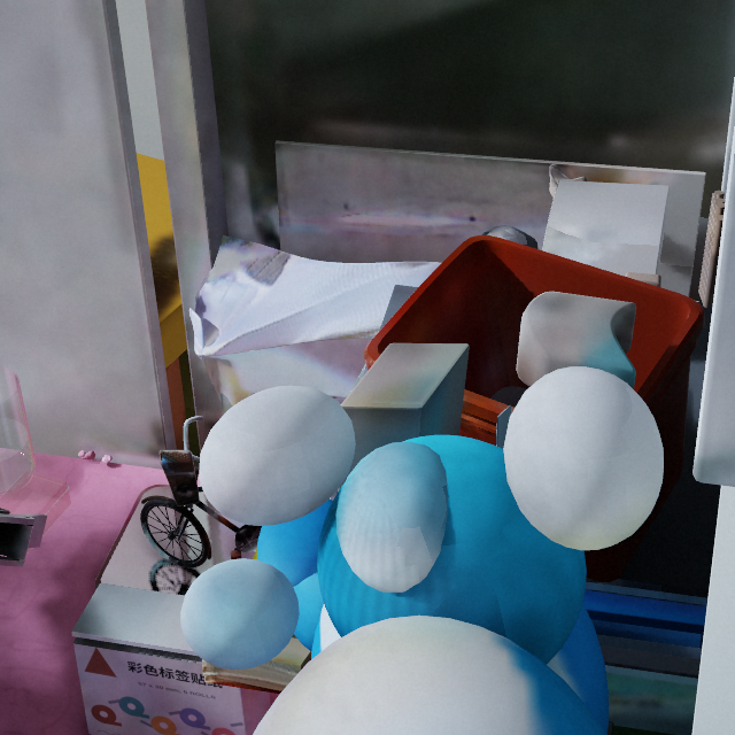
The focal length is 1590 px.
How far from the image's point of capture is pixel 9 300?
47.16 inches

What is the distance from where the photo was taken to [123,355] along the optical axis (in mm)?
1205

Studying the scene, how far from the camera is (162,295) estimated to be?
1974mm

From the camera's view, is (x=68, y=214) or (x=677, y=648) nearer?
(x=677, y=648)

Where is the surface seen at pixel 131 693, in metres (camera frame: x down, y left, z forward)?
(0.207, 0.150, 1.010)

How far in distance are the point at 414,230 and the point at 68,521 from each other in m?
0.347

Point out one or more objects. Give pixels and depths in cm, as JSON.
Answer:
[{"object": "white crumpled sheet", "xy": [255, 307], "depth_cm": 113.6}, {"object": "black miniature bicycle", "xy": [170, 461], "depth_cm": 109.2}]

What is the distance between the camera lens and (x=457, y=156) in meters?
1.103

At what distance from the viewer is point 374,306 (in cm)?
111.5

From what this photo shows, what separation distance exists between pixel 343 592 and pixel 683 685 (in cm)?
22.8

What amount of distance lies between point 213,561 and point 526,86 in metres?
0.407

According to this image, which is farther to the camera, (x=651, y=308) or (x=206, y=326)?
(x=206, y=326)

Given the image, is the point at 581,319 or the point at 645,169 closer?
the point at 581,319

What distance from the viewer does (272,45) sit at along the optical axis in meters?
1.110

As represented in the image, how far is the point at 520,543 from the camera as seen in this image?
0.533 metres

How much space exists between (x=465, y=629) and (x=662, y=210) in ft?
1.814

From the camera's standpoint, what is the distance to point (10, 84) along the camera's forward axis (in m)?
1.080

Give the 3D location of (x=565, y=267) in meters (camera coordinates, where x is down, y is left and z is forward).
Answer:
(-0.055, -0.107, 0.863)
